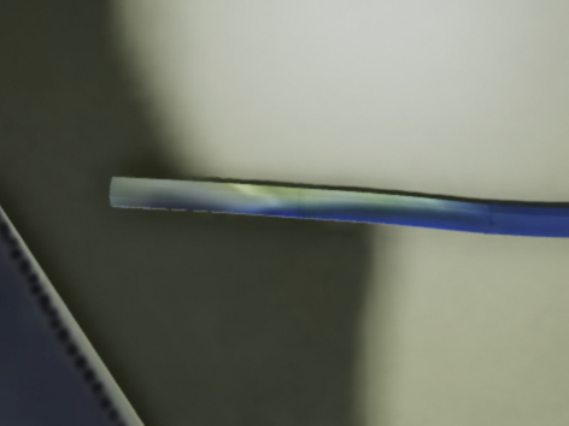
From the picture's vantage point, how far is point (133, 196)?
0.134 meters

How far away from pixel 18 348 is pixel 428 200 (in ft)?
0.302

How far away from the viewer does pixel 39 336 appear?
0.148 meters

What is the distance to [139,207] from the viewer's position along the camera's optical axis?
0.136 metres

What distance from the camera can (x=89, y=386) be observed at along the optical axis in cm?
15.3

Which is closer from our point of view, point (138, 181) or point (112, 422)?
point (138, 181)

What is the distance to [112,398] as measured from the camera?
0.506 feet

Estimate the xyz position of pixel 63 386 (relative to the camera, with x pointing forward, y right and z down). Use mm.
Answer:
(153, -49, 39)

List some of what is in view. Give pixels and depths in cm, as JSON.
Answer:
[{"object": "blue shoelace", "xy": [321, 206], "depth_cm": 13.6}, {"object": "dark grey strip", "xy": [51, 418], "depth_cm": 15.5}]

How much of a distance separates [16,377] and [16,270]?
0.027 metres

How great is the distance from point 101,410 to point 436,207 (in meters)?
0.086

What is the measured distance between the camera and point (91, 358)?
15.0 centimetres

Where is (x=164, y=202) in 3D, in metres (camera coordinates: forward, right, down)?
(0.135, -0.023, -0.002)

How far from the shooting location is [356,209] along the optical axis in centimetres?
13.6

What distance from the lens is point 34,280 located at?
0.143 meters
